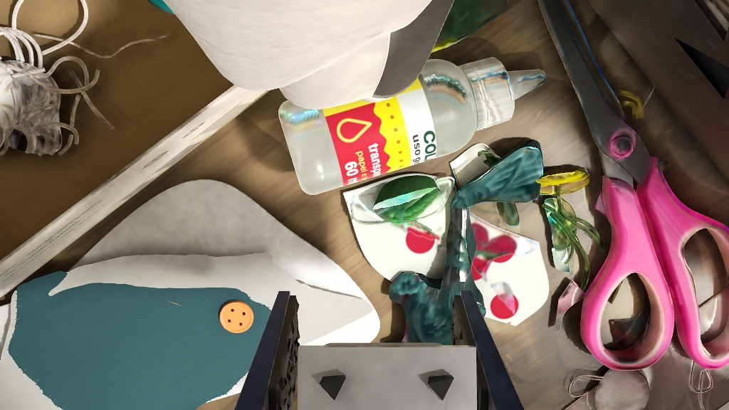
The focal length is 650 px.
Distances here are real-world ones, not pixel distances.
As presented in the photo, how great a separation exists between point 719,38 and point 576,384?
166 millimetres

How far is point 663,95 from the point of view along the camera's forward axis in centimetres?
26.4

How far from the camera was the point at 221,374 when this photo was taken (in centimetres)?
27.7

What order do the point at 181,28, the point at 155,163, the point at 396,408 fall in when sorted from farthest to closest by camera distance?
1. the point at 181,28
2. the point at 155,163
3. the point at 396,408

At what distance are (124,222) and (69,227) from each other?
6.5 centimetres

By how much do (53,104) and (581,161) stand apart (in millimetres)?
212

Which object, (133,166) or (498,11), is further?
(498,11)

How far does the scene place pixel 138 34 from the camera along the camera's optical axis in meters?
0.256

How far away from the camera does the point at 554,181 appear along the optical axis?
10.55 inches

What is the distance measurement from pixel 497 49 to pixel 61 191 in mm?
187

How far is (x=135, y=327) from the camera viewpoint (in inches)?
10.58

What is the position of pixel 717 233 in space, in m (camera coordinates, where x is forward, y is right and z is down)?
(0.270, 0.146, 0.012)

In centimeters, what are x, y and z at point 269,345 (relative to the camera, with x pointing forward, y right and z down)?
(17.7, -2.6, 3.8)

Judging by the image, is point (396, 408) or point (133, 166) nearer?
point (396, 408)

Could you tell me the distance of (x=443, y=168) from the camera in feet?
0.893

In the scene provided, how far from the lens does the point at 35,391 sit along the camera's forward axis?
275mm

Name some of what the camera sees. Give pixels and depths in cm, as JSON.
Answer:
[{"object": "pink scissors", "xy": [645, 216], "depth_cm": 27.1}]

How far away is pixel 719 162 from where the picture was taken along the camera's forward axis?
0.877 feet
